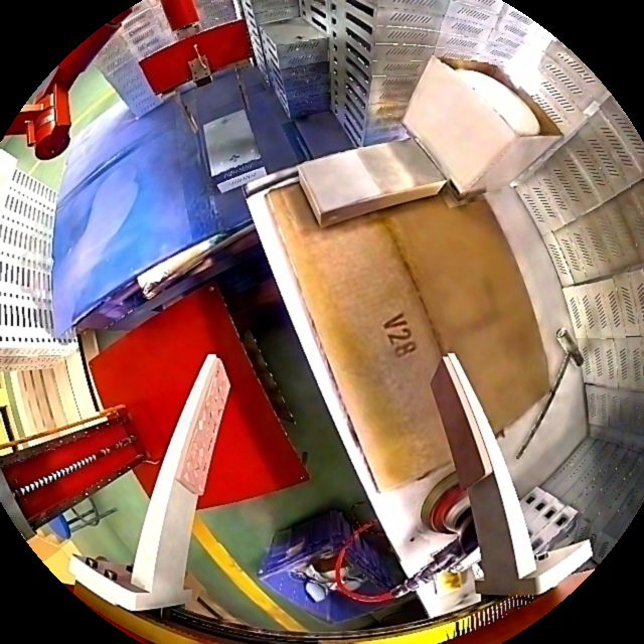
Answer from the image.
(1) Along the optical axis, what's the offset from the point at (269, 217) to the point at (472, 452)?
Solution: roughly -22.6 cm
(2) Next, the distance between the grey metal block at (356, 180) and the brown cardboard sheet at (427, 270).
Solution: roughly 13.4 cm
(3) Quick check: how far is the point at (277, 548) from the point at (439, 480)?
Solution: roughly 82.8 cm
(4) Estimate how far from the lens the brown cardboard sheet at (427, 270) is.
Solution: roughly 28.5 cm
